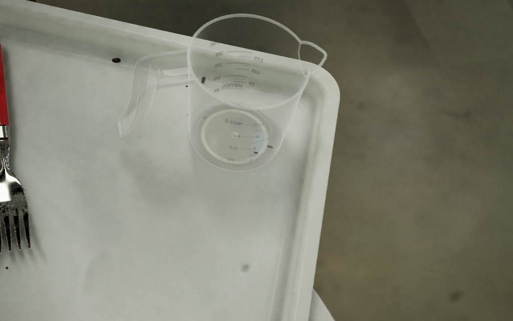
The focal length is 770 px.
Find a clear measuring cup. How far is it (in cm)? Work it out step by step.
Position in the image: (244, 133)
Endpoints: (138, 60), (295, 109)
Size in the image = sqrt((295 - 138)**2 + (109 - 60)**2) = 164 px
Actual size ~ 10.7 cm
Depth = focal length * actual size / size in the image = 770 * 10.7 / 164 = 50.2 cm
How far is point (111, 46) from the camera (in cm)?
59.7
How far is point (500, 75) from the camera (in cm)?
168.7
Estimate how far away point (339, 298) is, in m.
1.33
